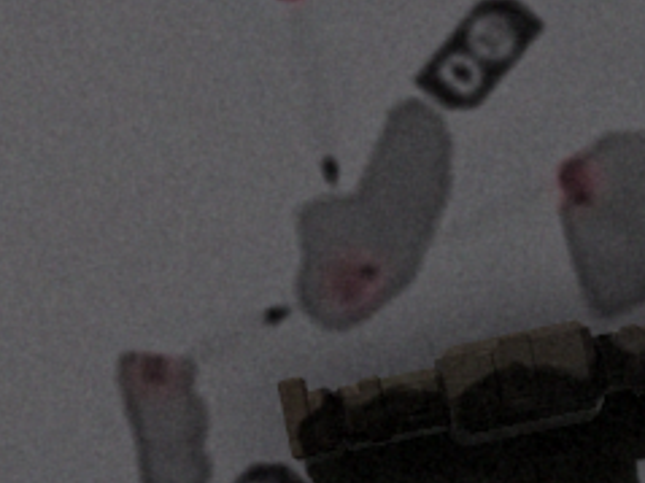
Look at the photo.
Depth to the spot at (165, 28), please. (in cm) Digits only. 14.3
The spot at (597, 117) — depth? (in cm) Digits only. 14.3
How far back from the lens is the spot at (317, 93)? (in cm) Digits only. 14.3
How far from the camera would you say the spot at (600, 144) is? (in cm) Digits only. 14.3
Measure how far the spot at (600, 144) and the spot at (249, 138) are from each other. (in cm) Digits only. 2.9
